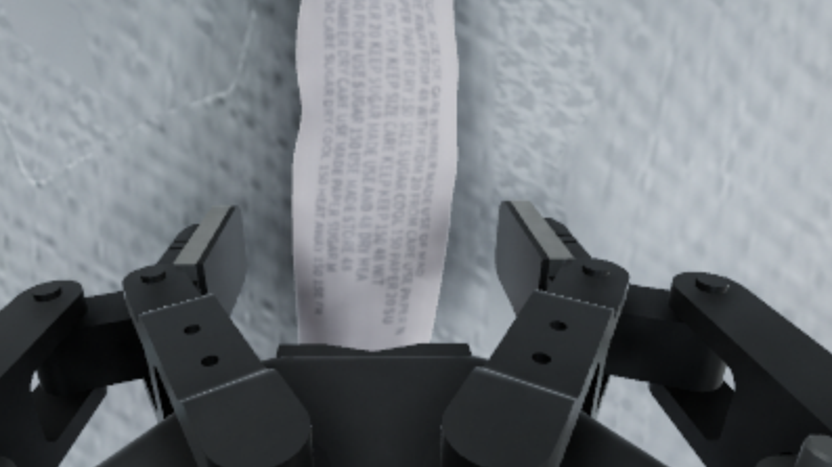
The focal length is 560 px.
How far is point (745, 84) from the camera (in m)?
0.16
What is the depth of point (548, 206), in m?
0.17
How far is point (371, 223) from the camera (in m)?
0.14
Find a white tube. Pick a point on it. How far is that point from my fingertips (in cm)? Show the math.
Where the fingertips would meet: pixel (369, 234), depth ≈ 15.6 cm
White tube: pixel (361, 172), depth ≈ 14.2 cm
Forward = object depth - fingertip depth = 14.2 - 15.6 = -1.4 cm
Right of the fingertips ≈ -0.3 cm
Down from the fingertips ≈ -1.6 cm
Total distance = sqrt(forward^2 + right^2 + down^2) = sqrt((-1.4)^2 + (-0.3)^2 + (-1.6)^2) = 2.1 cm
